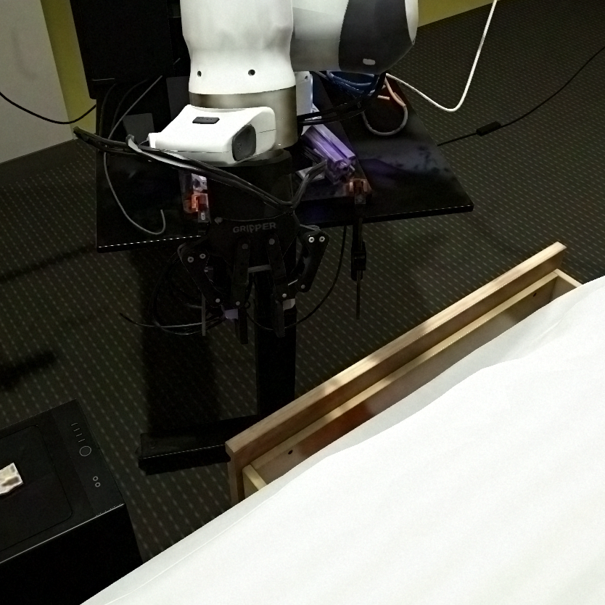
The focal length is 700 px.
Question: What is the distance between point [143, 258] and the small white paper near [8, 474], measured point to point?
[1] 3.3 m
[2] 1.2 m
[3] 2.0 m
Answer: 2

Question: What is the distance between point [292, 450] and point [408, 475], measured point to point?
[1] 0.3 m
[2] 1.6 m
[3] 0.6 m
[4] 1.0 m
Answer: 3

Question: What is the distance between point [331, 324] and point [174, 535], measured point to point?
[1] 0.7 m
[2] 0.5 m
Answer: 1

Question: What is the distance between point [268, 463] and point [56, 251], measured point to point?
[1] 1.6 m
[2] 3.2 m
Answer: 1

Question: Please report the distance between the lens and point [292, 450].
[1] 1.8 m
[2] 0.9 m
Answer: 2

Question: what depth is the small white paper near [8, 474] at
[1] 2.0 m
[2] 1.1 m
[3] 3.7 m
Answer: 2

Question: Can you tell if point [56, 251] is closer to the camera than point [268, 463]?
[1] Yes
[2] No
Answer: 2

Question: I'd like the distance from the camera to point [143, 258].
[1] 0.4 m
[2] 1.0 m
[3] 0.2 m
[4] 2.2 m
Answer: 4

